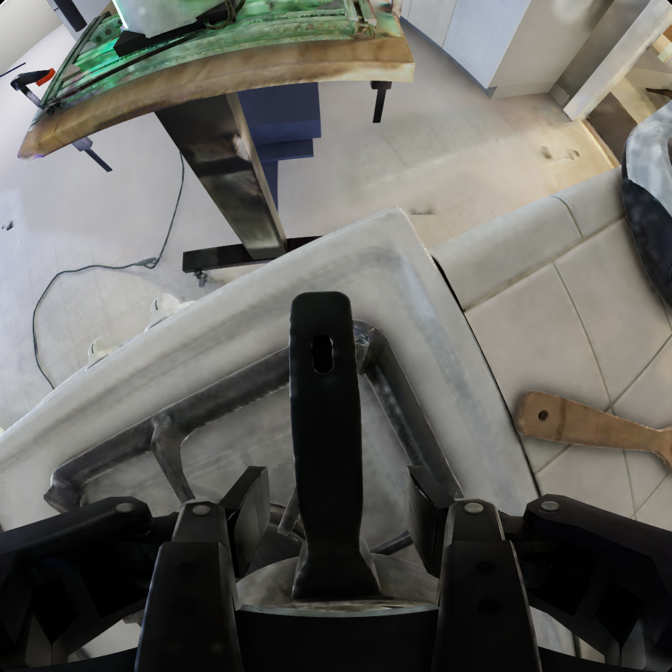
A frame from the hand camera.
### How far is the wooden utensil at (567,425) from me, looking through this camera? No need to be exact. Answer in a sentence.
In camera coordinates, the wooden utensil at (567,425) has a depth of 16 cm.

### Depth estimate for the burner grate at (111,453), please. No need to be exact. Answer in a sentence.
From where the picture was taken, the burner grate at (111,453) is about 16 cm away.

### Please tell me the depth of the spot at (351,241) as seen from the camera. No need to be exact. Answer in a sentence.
The spot at (351,241) appears at a camera distance of 18 cm.

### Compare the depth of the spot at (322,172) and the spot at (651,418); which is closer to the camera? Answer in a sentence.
When the spot at (322,172) and the spot at (651,418) are compared by distance to the camera, the closer is the spot at (651,418).

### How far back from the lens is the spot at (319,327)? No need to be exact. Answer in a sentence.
The spot at (319,327) has a depth from the camera of 9 cm.

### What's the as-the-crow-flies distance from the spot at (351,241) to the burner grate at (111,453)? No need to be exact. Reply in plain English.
Straight-line distance, the spot at (351,241) to the burner grate at (111,453): 19 cm.

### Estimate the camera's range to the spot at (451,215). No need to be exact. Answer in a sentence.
Looking through the camera, the spot at (451,215) is about 115 cm away.

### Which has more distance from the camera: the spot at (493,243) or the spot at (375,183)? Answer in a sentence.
Between the spot at (375,183) and the spot at (493,243), the object deeper in the scene is the spot at (375,183).

